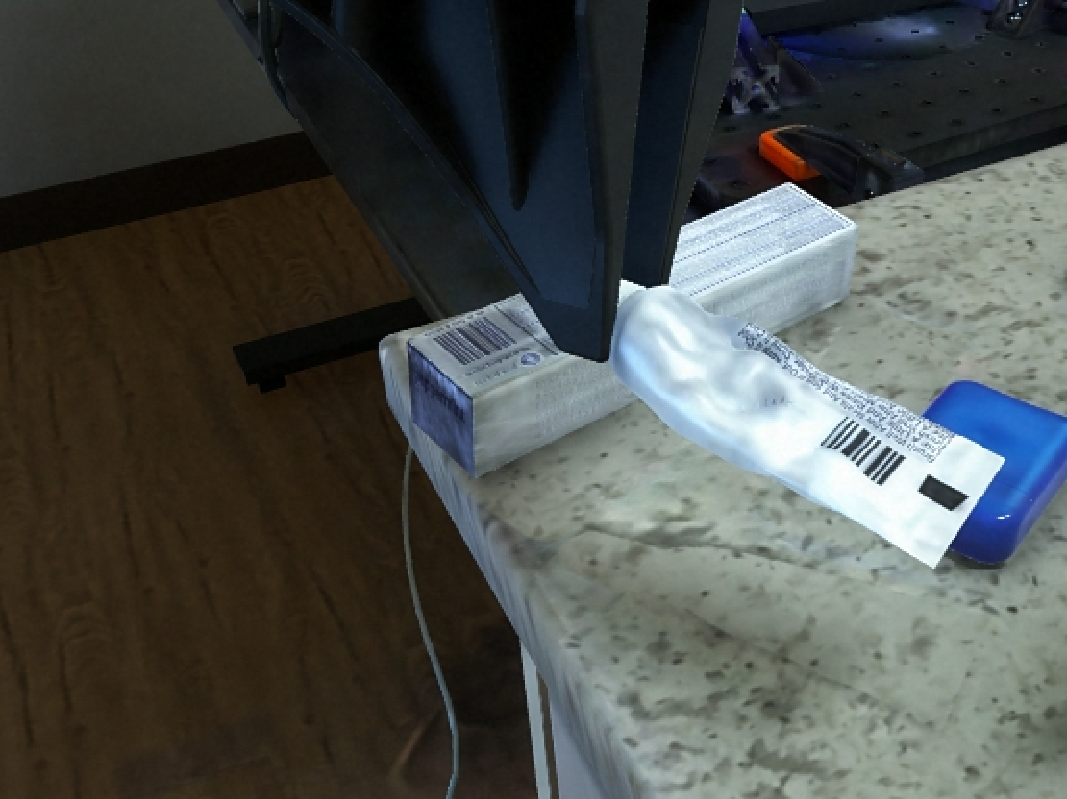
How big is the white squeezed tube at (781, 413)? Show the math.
Real size ≈ 8.1 cm
Edge pixels: (615, 324), (968, 515)
Size in pixels = √((968 - 615)² + (515 - 324)²) = 401 px
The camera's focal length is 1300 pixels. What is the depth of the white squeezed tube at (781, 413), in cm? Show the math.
Distance from the camera = focal length · real size / size in pixels = 1300 · 8.1 / 401 = 26.3 cm
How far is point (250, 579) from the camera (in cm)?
150.5
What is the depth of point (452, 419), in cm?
35.4
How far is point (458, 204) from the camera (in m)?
0.622
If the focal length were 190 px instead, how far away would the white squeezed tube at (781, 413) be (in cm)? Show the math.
Distance from the camera = focal length · real size / size in pixels = 190 · 8.1 / 401 = 3.8 cm
